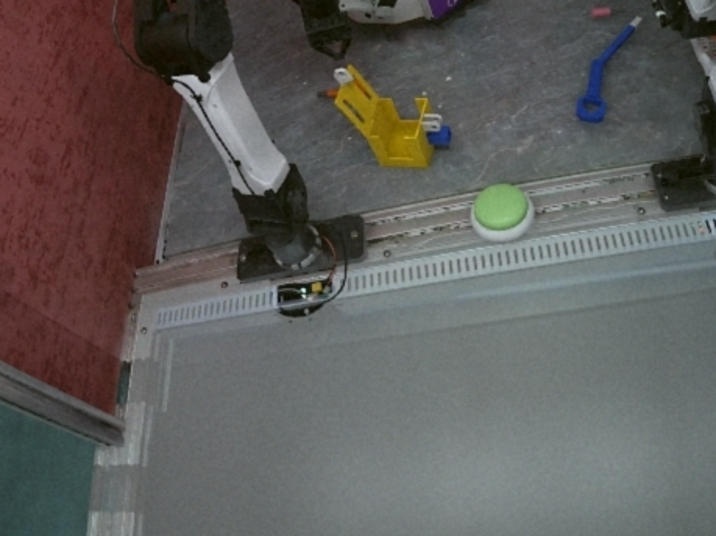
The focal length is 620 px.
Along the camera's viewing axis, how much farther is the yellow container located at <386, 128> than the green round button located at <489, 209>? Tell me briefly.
By about 5.5 inches.
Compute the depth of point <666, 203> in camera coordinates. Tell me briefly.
The depth is 29.2 inches.
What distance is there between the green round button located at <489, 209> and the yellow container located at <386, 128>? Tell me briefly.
Roughly 9.1 inches.
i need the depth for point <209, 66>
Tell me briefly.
About 24.3 inches.
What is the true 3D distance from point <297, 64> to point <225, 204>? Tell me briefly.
I get 12.6 inches.
